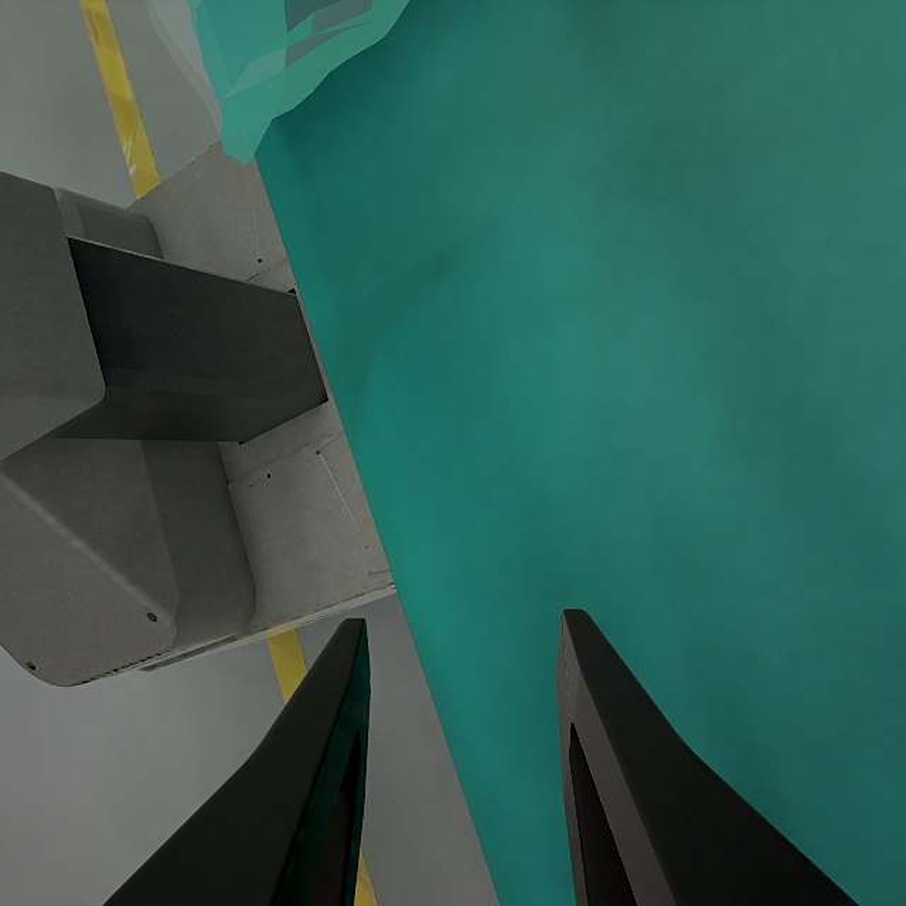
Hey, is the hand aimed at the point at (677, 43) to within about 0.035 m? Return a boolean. false
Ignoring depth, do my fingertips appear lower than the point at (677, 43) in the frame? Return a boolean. true
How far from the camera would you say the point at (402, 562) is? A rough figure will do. ~0.23 m
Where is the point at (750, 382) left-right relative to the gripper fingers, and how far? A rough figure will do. right: 0.06 m
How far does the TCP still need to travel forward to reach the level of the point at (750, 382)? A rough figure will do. ~0.08 m
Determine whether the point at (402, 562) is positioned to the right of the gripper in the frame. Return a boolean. false
